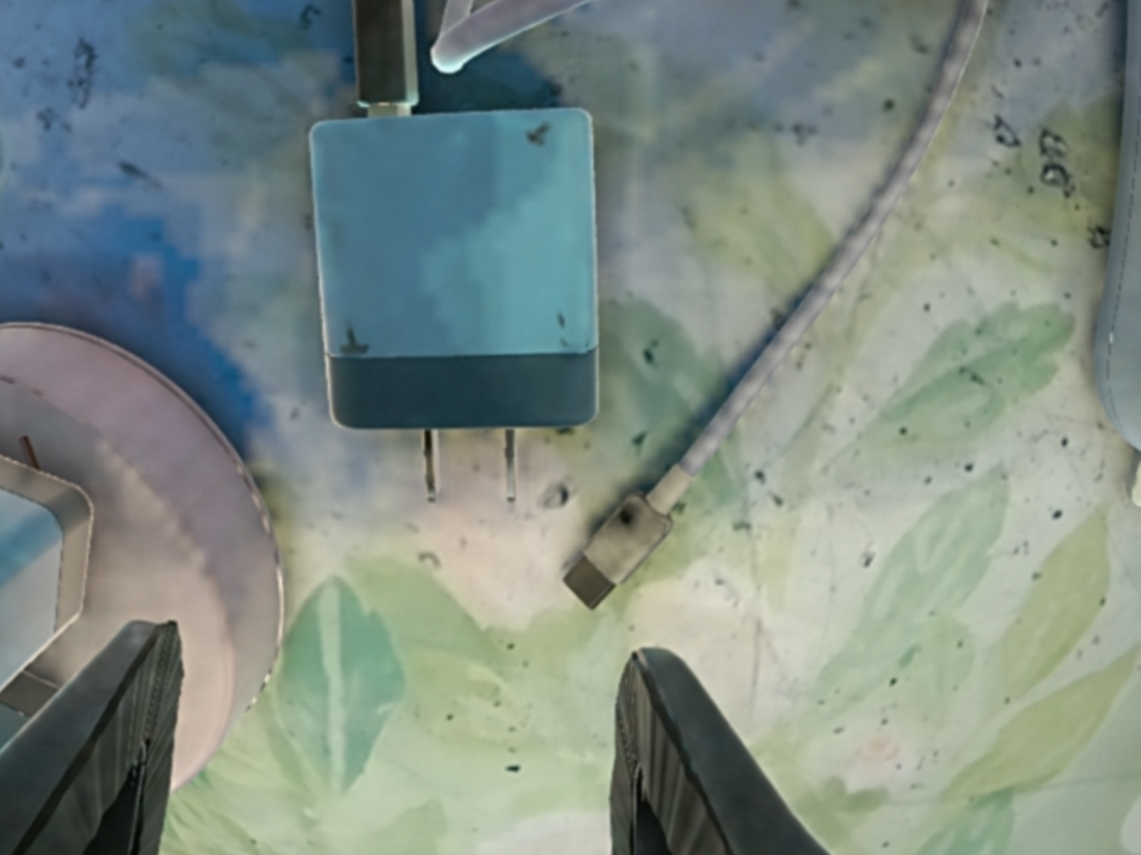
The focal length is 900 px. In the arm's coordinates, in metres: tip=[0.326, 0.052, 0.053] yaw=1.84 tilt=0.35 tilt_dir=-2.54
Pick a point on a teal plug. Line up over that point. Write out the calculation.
Teal plug: pixel (497, 249)
Where the gripper would land: (454, 485)
Gap right in the image ~ 0.005 m
Gap up in the image ~ 0.046 m
Image right, in the arm's axes = (cos(yaw), sin(yaw)) = (cos(1.84), sin(1.84)) = (-0.266, 0.964)
Image up, in the arm's axes = (-sin(yaw), cos(yaw)) = (-0.964, -0.266)
Move = gap right * image right + gap up * image up = 0.005 * (-0.266, 0.964) + 0.046 * (-0.964, -0.266) = (-0.046, -0.007) m
Target = tip + move = (0.326, 0.052) + (-0.046, -0.007) = (0.280, 0.045) m
Length of the move = sqrt((-0.046)**2 + (-0.007)**2) = 0.047 m
Lined up before the move (within 0.02 m)? 0.047 >= 0.02, so no
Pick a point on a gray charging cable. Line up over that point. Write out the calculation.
Gray charging cable: pixel (519, 10)
Where the gripper would land: (454, 485)
Gap right in the image ~ 0.009 m
Gap up in the image ~ 0.072 m
Image right, in the arm's axes = (cos(yaw), sin(yaw)) = (cos(1.84), sin(1.84)) = (-0.266, 0.964)
Image up, in the arm's axes = (-sin(yaw), cos(yaw)) = (-0.964, -0.266)
Move = gap right * image right + gap up * image up = 0.009 * (-0.266, 0.964) + 0.072 * (-0.964, -0.266) = (-0.072, -0.010) m
Target = tip + move = (0.326, 0.052) + (-0.072, -0.010) = (0.254, 0.042) m
Length of the move = sqrt((-0.072)**2 + (-0.010)**2) = 0.073 m
Lined up before the move (within 0.02 m)? 0.073 >= 0.02, so no
